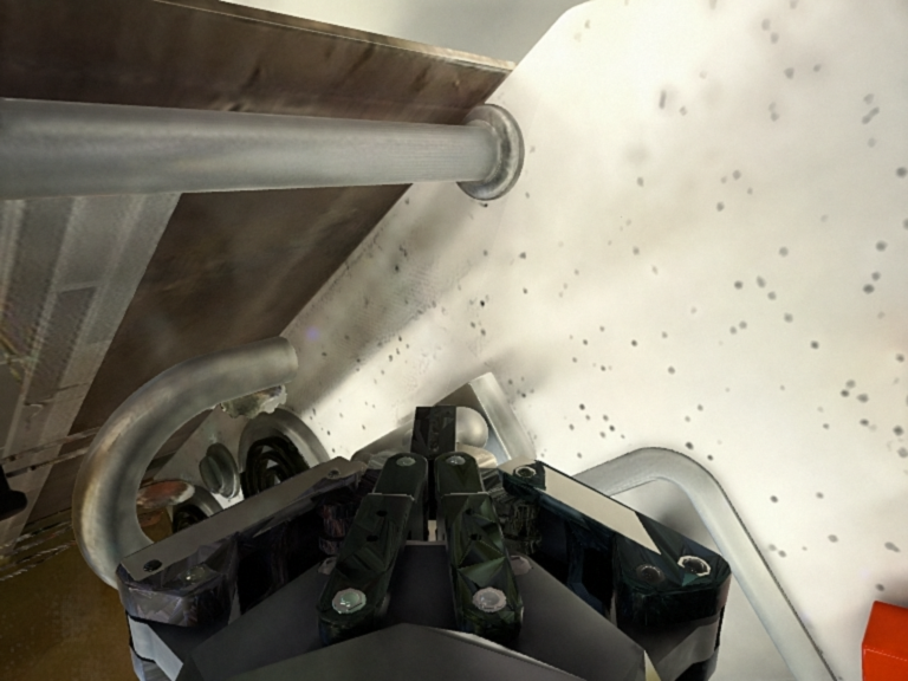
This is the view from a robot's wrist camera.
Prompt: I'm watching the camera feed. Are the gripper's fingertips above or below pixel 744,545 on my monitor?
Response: above

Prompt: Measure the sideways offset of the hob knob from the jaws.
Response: left by 21.2cm

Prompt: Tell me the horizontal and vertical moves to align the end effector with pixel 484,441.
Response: right by 2.0cm / down by 3.7cm

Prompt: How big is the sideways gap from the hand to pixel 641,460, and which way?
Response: right by 9.0cm

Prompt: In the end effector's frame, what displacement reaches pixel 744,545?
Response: right by 12.5cm / down by 6.2cm / forward by 2.1cm

